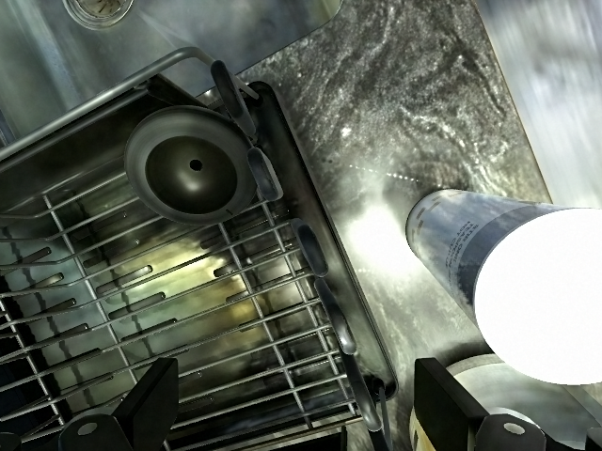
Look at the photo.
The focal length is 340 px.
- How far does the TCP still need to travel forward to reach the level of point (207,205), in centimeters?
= 11.5
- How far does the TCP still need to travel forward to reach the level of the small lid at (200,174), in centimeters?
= 11.3
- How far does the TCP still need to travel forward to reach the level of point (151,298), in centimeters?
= 21.4
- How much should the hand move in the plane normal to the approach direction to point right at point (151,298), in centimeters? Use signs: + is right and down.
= -14.4, 2.9
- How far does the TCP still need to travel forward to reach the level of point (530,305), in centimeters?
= 0.6
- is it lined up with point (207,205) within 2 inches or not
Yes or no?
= No.
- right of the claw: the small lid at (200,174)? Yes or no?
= No.
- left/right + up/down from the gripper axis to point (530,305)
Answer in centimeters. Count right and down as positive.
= 9.8, -2.4
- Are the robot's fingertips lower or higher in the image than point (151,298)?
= Lower.
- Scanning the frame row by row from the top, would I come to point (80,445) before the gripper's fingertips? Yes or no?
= No.
